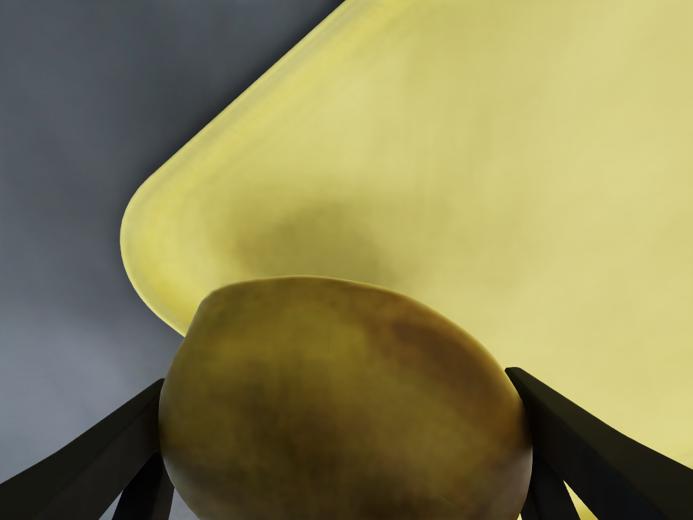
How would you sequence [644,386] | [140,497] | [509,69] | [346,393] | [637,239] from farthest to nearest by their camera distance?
[644,386], [637,239], [509,69], [140,497], [346,393]

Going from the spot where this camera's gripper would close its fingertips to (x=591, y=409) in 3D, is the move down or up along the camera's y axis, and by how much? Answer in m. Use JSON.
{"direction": "down", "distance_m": 0.024}

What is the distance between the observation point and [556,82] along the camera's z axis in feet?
0.425

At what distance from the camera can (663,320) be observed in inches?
6.68

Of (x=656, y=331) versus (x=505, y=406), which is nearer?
(x=505, y=406)

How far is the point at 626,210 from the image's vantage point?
0.486 ft

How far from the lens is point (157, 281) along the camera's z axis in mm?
155

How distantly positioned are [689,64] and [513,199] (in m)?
0.050

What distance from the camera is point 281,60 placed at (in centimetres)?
11.6

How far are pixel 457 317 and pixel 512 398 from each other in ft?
0.263

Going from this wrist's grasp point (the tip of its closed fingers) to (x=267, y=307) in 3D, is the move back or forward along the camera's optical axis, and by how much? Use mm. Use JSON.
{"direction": "back", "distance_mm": 28}

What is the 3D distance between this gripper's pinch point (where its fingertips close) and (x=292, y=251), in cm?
5.6

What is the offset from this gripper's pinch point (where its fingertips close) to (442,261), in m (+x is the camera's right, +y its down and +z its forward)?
(0.029, -0.029, 0.044)

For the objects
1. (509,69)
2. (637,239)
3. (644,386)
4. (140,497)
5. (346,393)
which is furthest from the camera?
(644,386)

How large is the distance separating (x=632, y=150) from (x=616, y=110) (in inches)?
0.49

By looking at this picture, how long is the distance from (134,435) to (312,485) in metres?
0.034

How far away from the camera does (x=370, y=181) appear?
0.147 metres

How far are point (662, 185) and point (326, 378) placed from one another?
0.371 ft

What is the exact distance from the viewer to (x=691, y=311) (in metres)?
0.167

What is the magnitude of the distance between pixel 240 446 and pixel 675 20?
126 mm

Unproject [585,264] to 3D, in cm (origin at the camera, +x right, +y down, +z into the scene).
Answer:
(7.0, 0.1, 15.9)

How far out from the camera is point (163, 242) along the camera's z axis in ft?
0.503

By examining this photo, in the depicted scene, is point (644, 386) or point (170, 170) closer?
point (170, 170)

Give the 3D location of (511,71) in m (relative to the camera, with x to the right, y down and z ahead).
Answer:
(0.039, -0.045, 0.128)

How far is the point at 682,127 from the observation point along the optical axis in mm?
134

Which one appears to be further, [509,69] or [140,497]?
[509,69]

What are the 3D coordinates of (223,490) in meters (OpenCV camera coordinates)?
(-0.018, 0.035, 0.082)
